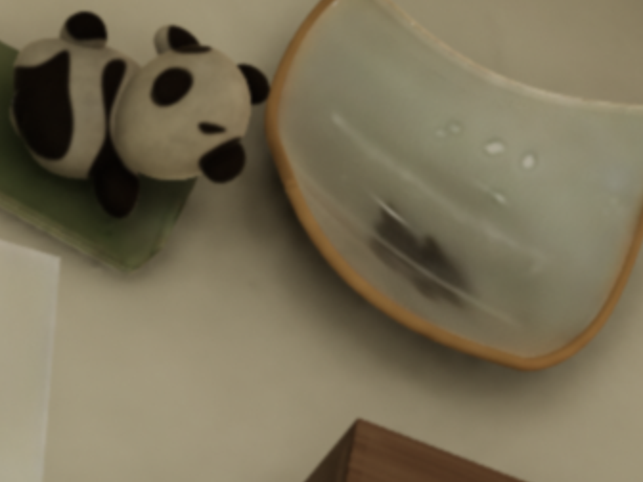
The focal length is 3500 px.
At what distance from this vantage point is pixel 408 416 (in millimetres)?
794

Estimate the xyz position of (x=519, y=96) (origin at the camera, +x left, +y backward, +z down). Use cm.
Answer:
(-4.7, -82.8, -3.4)

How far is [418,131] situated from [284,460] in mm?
103

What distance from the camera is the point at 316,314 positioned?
0.80 meters

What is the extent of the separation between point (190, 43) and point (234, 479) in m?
0.10

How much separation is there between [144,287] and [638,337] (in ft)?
0.43

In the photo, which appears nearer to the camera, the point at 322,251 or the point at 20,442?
the point at 20,442

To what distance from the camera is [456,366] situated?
811 millimetres

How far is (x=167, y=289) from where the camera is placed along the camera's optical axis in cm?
78.7

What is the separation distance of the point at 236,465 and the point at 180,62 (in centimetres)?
9.0

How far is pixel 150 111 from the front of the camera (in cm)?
76.6

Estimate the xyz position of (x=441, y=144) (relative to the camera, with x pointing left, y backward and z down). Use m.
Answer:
(-0.028, -0.833, -0.023)

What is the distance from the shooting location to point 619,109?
32.57 inches

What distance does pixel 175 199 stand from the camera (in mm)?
798

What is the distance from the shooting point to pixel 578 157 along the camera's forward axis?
832 millimetres

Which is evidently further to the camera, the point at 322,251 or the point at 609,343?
the point at 609,343

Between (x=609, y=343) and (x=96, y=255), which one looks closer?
(x=96, y=255)
